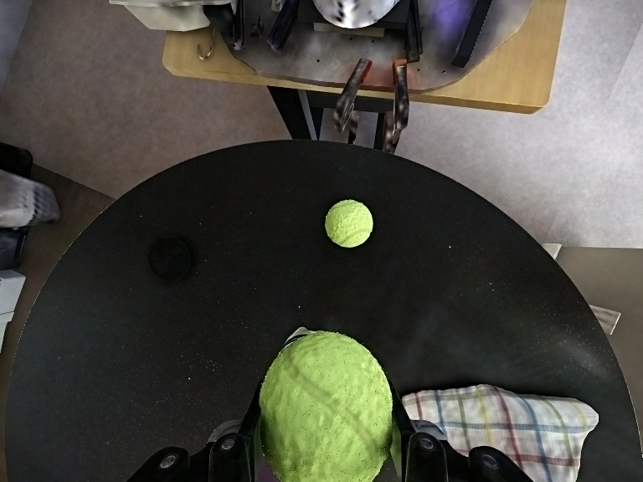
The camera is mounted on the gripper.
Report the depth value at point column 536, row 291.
33.5 cm

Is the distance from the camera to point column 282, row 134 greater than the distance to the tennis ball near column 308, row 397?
Yes

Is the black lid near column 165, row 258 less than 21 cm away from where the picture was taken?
No

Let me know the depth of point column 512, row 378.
33.8 cm

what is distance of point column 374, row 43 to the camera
37.4 cm

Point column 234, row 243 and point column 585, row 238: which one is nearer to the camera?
Point column 234, row 243

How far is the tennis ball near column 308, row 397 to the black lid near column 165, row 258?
38.9 cm

